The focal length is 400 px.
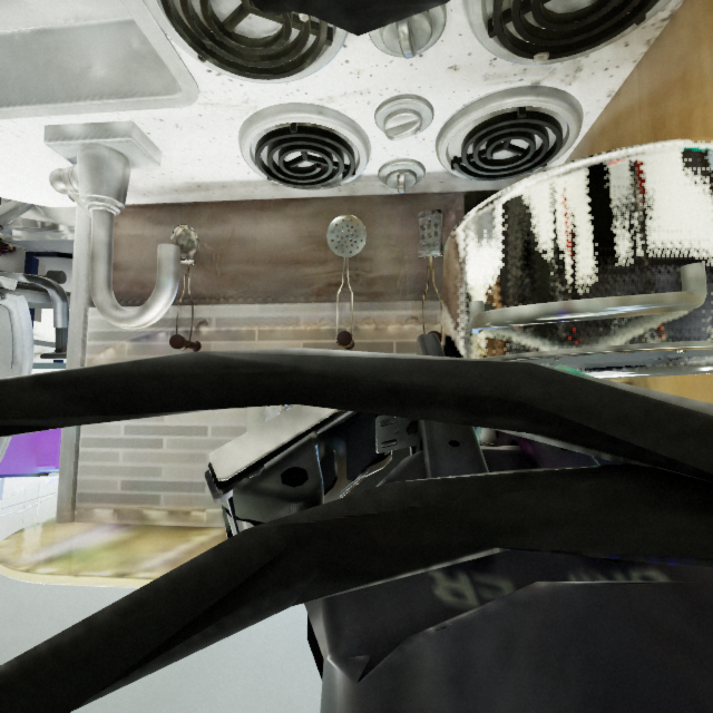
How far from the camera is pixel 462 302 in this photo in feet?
0.465

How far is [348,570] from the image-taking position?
0.017m

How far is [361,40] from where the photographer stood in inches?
11.57

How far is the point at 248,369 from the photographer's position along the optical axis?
0.026 meters

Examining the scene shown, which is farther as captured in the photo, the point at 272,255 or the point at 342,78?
the point at 272,255

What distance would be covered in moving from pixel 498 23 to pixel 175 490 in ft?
1.745

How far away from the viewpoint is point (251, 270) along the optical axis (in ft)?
1.726

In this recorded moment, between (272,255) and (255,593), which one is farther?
(272,255)

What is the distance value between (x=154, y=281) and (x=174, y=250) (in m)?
0.191

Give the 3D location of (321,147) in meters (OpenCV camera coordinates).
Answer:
(-0.034, -0.203, 0.394)

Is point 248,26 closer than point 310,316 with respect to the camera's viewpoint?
Yes

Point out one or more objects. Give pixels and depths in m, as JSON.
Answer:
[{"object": "hob knob", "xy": [407, 121], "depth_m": 0.365}, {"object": "hanging spatula", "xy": [425, 234], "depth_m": 0.449}, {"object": "tap spout", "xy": [157, 306], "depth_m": 0.372}]

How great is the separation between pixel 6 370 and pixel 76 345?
1.155 m

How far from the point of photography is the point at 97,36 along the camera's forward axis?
13.89 inches

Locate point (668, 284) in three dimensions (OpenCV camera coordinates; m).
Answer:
(0.077, -0.018, 0.100)

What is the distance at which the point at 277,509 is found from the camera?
8.1cm

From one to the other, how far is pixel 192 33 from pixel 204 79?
2.31 inches

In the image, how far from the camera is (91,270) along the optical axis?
1.290 ft
